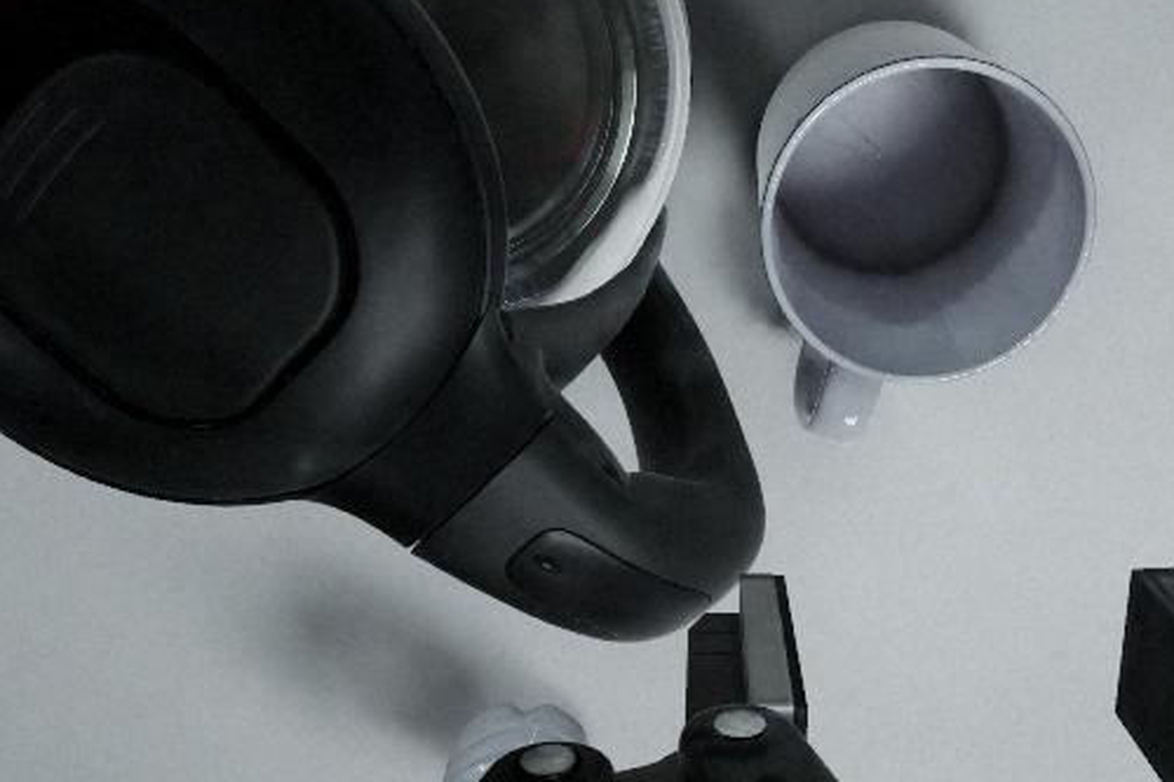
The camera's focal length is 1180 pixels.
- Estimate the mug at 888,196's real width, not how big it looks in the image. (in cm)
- 8.8 centimetres wide.
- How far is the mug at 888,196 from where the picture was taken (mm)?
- About 402 millimetres from the camera.
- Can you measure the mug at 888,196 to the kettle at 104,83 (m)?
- roughly 0.271 metres
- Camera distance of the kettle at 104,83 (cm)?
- Approximately 17.9 centimetres.
